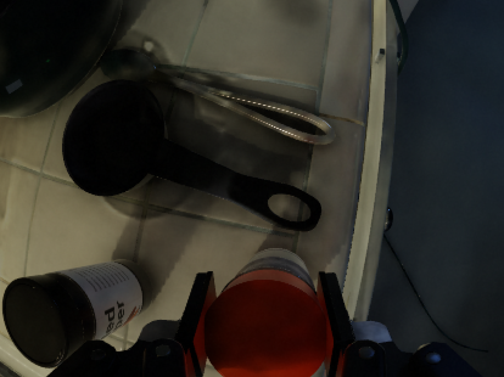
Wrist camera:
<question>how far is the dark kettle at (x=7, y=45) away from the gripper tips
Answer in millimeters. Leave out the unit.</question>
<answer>225</answer>
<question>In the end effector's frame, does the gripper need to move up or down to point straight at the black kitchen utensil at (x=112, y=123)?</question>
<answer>up</answer>
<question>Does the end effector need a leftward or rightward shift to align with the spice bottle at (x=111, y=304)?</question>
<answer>left</answer>
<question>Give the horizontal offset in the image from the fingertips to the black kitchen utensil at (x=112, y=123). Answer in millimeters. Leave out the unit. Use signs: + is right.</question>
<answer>-126</answer>
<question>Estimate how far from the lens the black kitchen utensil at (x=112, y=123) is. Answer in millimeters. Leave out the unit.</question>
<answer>222</answer>
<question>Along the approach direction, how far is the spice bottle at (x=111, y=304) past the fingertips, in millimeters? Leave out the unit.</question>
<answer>12</answer>
